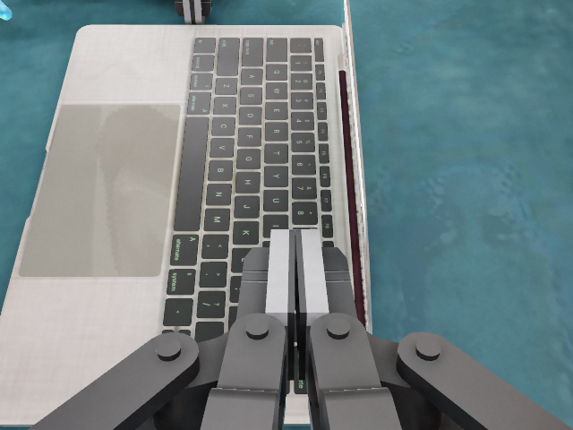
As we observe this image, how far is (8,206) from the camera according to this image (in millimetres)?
381

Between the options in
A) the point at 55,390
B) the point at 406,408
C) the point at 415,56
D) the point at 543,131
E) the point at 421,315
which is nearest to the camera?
the point at 406,408

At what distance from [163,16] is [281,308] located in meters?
0.408

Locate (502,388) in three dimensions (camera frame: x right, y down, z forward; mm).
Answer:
(41, 33, 110)

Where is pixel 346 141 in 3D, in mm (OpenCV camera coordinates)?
(42, -51, 396)

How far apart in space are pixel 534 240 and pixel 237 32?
26.7 cm

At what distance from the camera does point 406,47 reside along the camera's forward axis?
46.1cm

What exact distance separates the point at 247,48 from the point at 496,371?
0.941 feet

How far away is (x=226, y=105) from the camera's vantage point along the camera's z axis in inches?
16.22

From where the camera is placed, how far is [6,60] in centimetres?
45.2

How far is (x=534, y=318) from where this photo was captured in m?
0.342

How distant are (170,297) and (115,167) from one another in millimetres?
104

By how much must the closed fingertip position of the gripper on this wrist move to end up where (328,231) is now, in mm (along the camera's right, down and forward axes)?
(23, -5, 197)

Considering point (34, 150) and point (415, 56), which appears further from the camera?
point (415, 56)

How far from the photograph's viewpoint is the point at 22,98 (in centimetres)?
43.1

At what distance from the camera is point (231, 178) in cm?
37.8

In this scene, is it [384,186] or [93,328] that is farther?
[384,186]

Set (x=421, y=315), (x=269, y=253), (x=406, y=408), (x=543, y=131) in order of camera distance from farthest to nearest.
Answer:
(x=543, y=131) > (x=421, y=315) > (x=269, y=253) > (x=406, y=408)

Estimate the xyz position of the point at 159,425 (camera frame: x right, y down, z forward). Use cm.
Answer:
(-2.7, 4.5, 12.3)

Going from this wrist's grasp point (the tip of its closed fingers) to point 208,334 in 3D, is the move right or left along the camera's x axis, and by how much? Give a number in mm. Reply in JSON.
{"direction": "left", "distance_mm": 46}

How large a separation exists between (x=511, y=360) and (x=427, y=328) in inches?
1.95

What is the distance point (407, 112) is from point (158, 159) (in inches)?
7.25

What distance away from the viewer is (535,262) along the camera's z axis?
1.184ft

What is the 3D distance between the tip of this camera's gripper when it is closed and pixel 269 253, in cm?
1.0

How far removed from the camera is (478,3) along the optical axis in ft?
1.607

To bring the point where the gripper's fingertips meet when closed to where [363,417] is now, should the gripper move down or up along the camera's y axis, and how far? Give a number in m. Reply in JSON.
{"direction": "down", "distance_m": 0.019}

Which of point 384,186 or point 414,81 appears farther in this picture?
point 414,81
